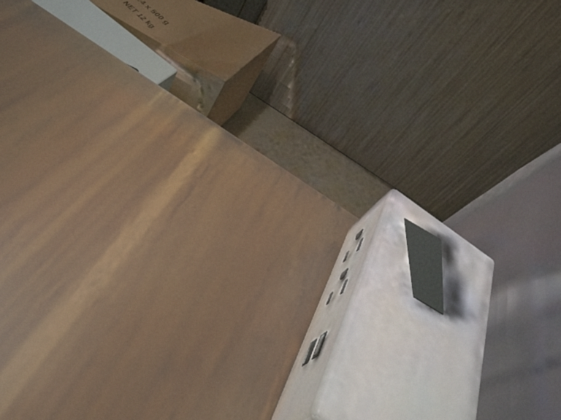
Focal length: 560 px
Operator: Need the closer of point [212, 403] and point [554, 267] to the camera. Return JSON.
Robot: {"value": "point [212, 403]"}
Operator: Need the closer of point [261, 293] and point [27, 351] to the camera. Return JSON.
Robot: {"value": "point [27, 351]"}
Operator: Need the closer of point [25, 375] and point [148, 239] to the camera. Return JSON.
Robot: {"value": "point [25, 375]"}
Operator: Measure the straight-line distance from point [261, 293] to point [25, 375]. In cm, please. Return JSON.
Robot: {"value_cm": 11.2}
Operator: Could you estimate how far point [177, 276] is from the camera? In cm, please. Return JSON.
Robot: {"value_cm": 26.2}
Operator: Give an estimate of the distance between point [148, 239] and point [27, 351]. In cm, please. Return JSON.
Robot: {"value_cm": 7.4}
